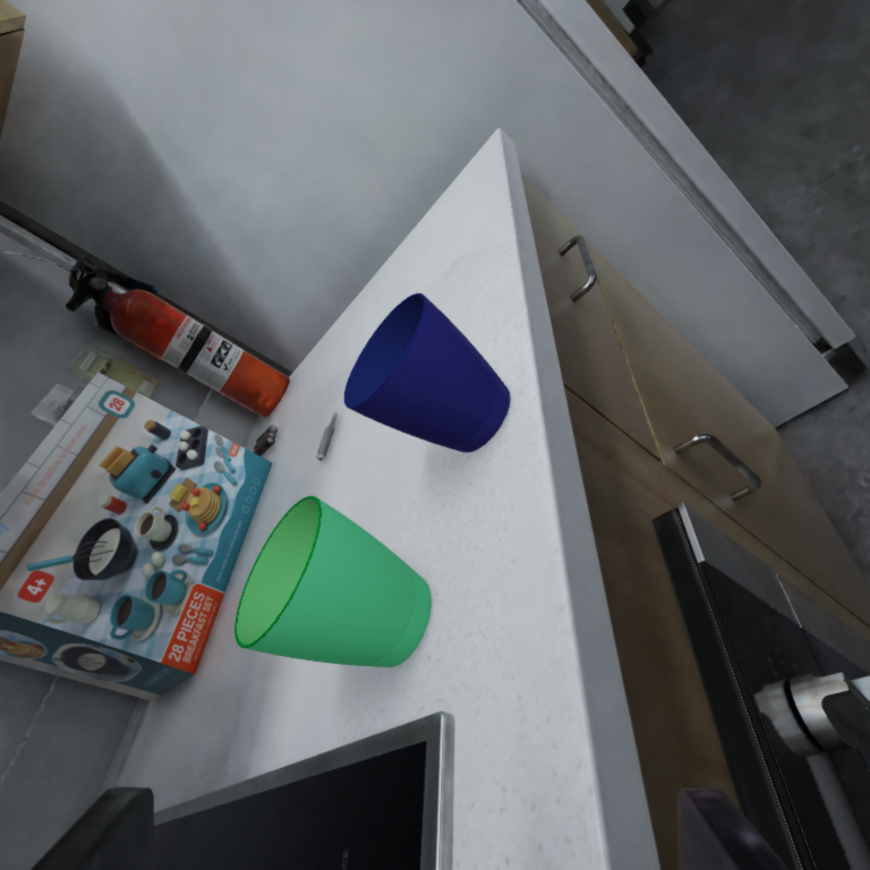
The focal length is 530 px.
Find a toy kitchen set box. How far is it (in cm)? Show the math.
Location: (124, 494)
Endpoints: (63, 677), (163, 406)
Span in the image = sqrt((163 - 63)^2 + (677 - 406)^2) = 289 px
Physical span ≈ 31.0 cm
Depth = focal length * physical span / span in the image = 530 * 31.0 / 289 = 56.9 cm
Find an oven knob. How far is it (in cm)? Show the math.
Location: (812, 702)
Endpoints: (805, 728), (855, 686)
Span in the image = sqrt((855 - 805)^2 + (728 - 686)^2) = 65 px
Physical span ≈ 3.5 cm
Depth = focal length * physical span / span in the image = 530 * 3.5 / 65 = 28.5 cm
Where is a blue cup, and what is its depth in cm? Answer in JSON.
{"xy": [411, 366], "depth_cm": 27.4}
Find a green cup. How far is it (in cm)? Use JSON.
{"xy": [298, 589], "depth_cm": 22.9}
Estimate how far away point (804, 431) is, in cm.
108.5
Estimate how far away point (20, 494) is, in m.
0.520
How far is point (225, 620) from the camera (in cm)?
55.2
